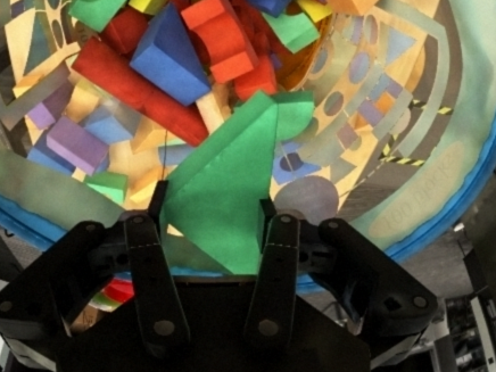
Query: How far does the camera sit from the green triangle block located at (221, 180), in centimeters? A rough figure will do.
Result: 14cm
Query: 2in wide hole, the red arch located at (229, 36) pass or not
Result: yes
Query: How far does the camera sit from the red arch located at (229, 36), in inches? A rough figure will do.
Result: 11in
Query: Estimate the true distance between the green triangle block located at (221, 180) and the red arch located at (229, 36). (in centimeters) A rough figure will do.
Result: 18cm
